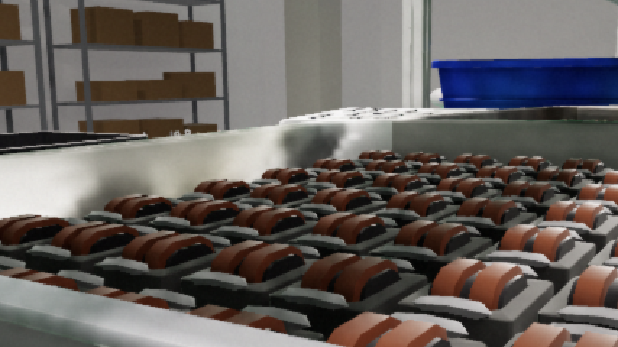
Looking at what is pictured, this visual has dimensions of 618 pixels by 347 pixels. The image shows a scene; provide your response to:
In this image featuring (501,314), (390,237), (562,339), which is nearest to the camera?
(562,339)

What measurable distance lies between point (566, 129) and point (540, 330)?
0.409 metres

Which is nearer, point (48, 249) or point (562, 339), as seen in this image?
point (562, 339)

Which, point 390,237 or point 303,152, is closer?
point 390,237

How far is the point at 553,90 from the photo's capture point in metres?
1.294

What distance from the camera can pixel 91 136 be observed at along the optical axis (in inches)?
51.20

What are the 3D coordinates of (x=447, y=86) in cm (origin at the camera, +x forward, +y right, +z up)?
(135.9, 26.6, 16.7)

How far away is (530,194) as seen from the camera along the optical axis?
0.370 meters

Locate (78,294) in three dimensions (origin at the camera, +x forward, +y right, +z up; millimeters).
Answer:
(118, -38, -20)

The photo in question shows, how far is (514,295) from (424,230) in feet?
0.237

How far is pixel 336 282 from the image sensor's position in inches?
8.39

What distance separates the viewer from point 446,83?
4.455ft

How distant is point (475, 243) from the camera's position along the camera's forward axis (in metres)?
0.279

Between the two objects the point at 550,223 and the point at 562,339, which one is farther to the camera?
the point at 550,223

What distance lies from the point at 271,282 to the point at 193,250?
1.80 inches

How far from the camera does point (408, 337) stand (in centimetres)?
15.6

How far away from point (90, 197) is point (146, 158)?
0.049 metres

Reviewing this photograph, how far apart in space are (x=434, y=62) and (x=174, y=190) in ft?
3.230

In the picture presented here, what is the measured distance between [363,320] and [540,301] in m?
0.071

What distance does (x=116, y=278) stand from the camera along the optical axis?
255 millimetres

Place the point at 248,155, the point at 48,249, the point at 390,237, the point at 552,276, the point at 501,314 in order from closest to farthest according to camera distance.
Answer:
the point at 501,314
the point at 552,276
the point at 48,249
the point at 390,237
the point at 248,155

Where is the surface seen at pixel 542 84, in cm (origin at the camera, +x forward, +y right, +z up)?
(129.8, 42.8, 16.3)

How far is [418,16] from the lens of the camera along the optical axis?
4.196ft
